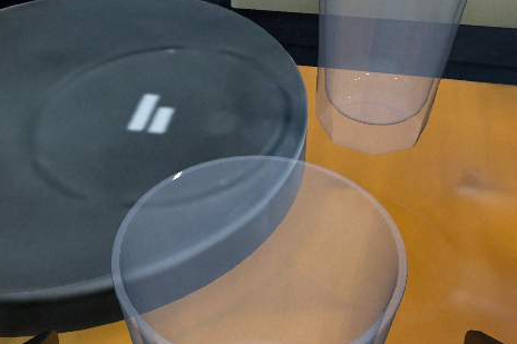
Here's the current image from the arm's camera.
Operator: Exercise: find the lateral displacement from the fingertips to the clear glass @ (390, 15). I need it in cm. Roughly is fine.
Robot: right by 4 cm
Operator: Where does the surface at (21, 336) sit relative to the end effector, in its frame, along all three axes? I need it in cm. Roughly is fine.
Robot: left by 6 cm, down by 3 cm and forward by 5 cm
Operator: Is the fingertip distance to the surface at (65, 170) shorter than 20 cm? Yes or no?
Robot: yes
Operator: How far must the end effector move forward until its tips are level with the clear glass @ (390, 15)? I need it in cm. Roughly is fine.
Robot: 10 cm
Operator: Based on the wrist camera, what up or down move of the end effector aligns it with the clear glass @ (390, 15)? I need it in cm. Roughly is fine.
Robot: up by 6 cm
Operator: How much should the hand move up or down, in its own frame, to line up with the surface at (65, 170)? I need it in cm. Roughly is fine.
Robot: up by 1 cm
